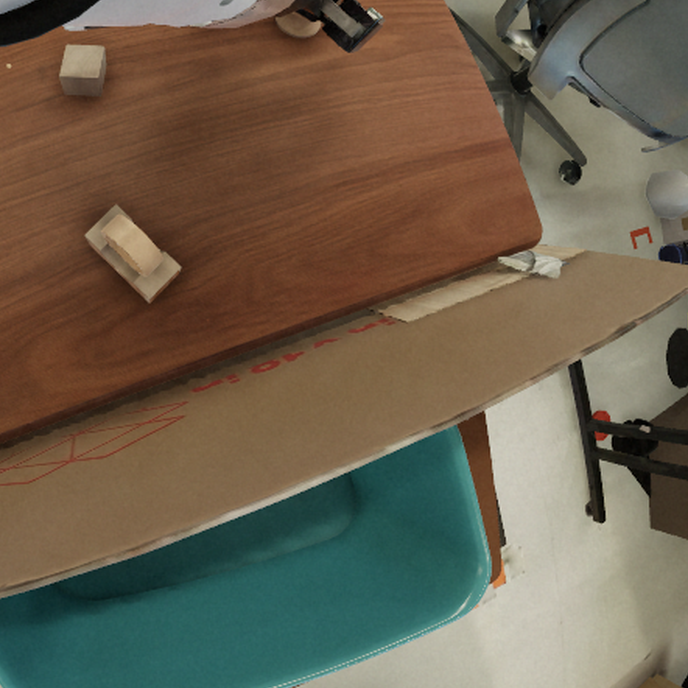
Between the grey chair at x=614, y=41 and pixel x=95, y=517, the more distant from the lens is the grey chair at x=614, y=41.
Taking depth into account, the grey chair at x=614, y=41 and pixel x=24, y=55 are 85.2 centimeters apart.
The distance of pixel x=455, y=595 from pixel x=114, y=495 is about 30.6 centimeters.
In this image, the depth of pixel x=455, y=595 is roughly 40.8 centimeters.
